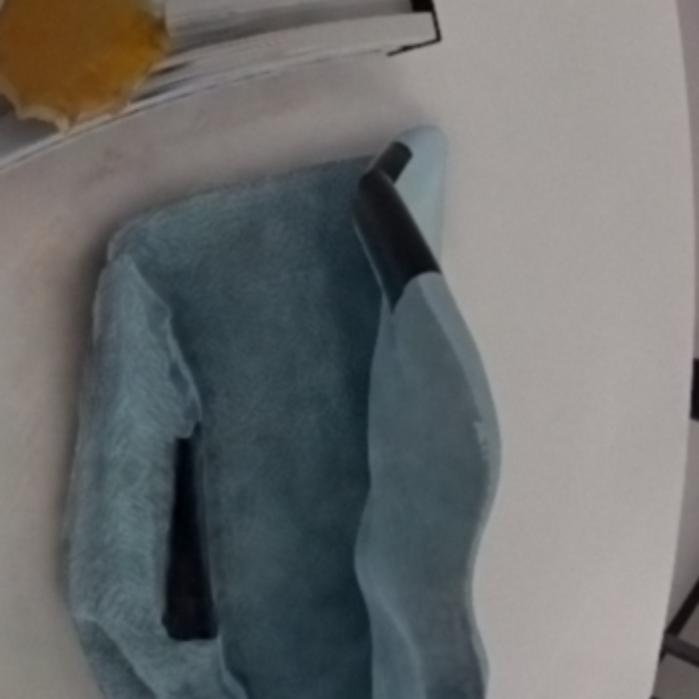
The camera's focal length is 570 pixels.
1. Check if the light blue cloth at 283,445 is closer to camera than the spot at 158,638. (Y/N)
N.
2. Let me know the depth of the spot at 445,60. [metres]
I'd estimate 0.152 metres.
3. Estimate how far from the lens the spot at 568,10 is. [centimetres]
Estimated at 18.0 centimetres.
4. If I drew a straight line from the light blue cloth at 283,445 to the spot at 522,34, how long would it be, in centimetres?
They're about 15.4 centimetres apart.
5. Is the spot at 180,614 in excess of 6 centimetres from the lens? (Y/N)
Y.
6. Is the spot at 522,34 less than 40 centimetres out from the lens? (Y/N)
Y.
